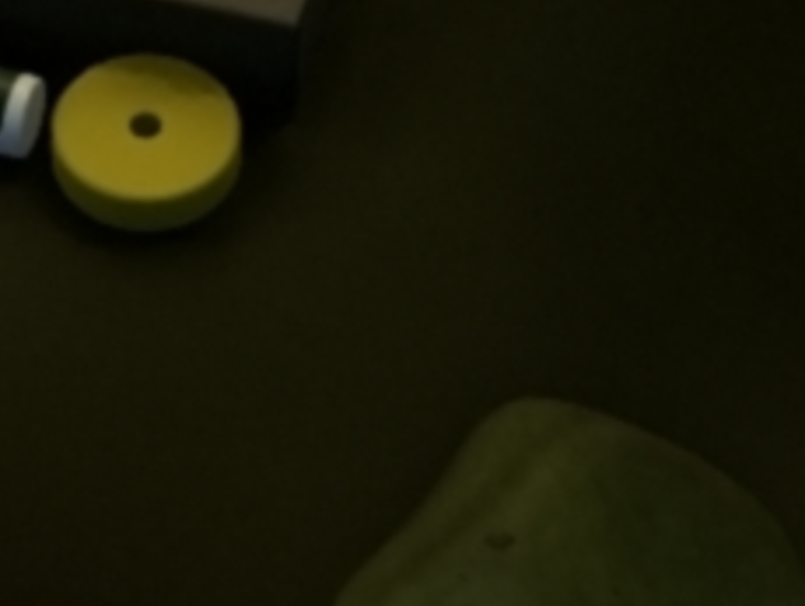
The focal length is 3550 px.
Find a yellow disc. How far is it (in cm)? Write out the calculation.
Location: (134, 148)
Edge pixels: (53, 143), (241, 143)
Apparent span = 241 − 53 = 188 px
True span ≈ 3.6 cm
Distance = focal length × true span / apparent span = 3550 × 3.6 / 188 = 68.0 cm
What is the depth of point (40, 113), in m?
0.690
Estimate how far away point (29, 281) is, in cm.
67.4
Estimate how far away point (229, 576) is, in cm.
63.4
